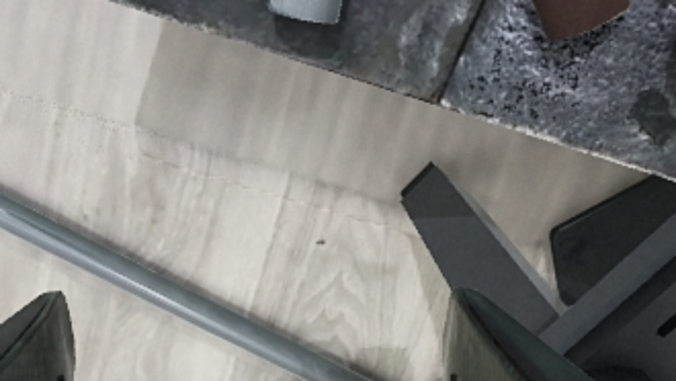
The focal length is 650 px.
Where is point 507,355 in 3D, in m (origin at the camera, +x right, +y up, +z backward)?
(0.019, -0.019, -0.083)

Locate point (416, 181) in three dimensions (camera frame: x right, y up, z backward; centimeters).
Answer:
(6.2, 1.1, -55.1)

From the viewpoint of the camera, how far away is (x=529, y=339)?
0.087 m

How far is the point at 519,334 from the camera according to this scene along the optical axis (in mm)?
88

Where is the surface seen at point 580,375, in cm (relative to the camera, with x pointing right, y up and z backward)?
(2.6, -2.0, -7.8)

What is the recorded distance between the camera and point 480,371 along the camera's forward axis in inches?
3.42

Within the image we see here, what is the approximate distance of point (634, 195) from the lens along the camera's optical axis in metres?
0.581

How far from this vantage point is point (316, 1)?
22.4 cm

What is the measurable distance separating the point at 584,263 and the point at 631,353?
1.027ft

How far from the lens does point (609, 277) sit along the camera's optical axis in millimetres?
307

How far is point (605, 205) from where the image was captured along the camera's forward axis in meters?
0.582

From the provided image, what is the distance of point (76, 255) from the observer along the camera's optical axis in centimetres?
51.1

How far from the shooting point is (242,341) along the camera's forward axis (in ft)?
1.840

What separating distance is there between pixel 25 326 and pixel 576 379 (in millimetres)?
67
